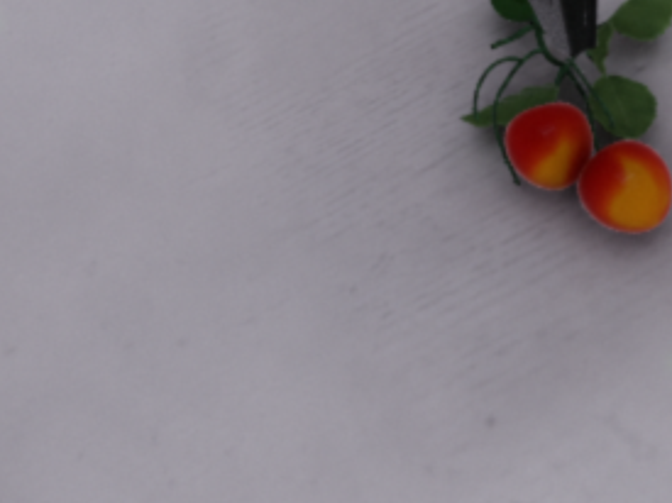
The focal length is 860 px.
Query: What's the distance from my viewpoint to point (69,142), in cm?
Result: Close to 29.5 centimetres.
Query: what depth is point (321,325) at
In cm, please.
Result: I'd estimate 23.8 centimetres.
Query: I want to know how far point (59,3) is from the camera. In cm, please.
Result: It's 33.5 centimetres away.
